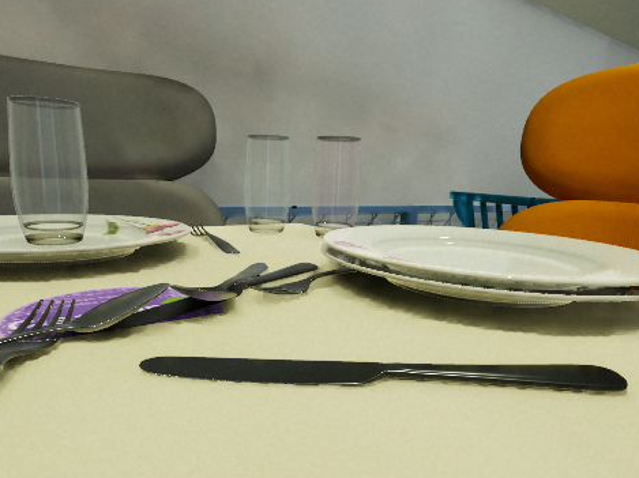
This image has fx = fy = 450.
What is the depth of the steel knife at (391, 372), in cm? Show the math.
Real size ≈ 21.5 cm
Opposite edges: (139, 367), (625, 378)
Apparent size = √((625 - 139)² + (378 - 367)²) = 486 px
Distance from the camera = focal length · real size / apparent size = 450 · 21.5 / 486 = 19.9 cm
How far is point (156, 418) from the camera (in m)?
0.163
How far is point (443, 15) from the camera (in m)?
1.579
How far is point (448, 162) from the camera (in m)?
1.750
